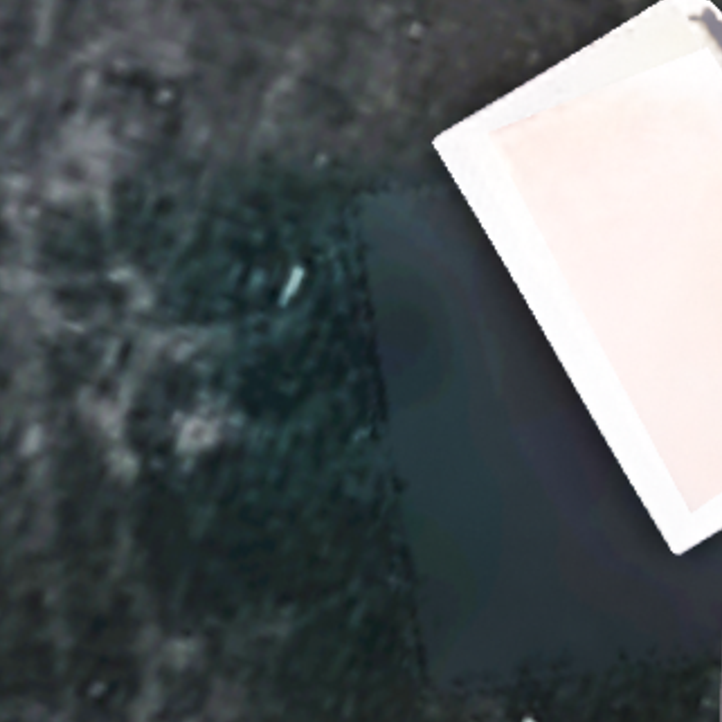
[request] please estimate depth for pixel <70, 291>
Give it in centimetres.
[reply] About 34.0 cm
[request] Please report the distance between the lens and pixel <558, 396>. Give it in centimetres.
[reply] About 34.2 cm
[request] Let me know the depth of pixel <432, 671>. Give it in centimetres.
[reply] About 34.6 cm
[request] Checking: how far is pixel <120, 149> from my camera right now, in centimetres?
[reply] About 33.8 cm
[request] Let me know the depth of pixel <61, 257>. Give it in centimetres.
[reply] About 33.9 cm
